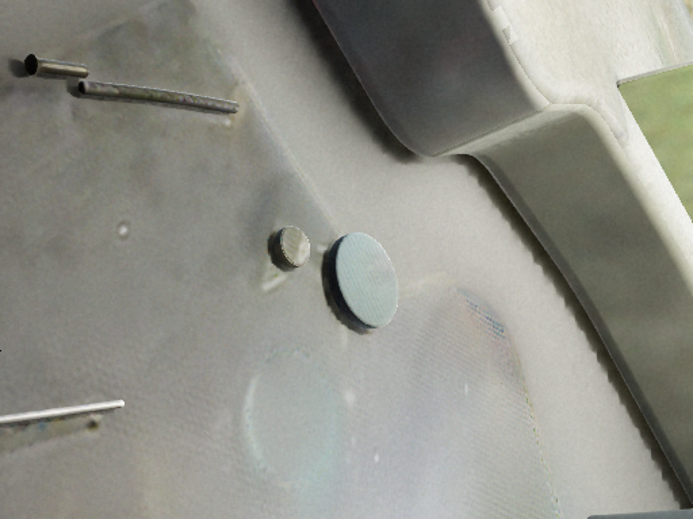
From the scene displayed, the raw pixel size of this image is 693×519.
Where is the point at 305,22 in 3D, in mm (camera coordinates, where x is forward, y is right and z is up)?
(174, -10, 55)

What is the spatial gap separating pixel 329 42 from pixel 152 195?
0.074 meters

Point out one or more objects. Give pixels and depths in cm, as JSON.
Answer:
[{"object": "pale round disc", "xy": [372, 276], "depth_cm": 16.1}, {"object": "thin rod", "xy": [222, 104], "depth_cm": 14.1}, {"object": "small short cylinder", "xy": [298, 243], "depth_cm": 14.6}, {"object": "long needle", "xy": [80, 410], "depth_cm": 10.3}]

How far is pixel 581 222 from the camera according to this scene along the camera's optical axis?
0.218 m

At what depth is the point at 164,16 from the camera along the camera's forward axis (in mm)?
139

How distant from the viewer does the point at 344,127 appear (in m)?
0.174

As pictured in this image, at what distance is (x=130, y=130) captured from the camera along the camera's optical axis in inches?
4.94

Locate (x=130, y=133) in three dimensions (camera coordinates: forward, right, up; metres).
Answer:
(0.125, -0.036, 0.021)

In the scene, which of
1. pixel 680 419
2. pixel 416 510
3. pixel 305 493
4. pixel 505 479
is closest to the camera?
pixel 305 493

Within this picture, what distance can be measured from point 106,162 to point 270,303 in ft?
0.129

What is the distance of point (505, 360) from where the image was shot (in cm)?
20.3

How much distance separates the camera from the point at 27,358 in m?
0.101

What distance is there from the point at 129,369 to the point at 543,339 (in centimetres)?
14.4

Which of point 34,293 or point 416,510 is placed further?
point 416,510

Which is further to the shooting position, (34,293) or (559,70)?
(559,70)

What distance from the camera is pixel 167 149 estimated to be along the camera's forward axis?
13.1 cm

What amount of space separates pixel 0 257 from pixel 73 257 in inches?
0.43

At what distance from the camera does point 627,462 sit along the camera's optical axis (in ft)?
0.810
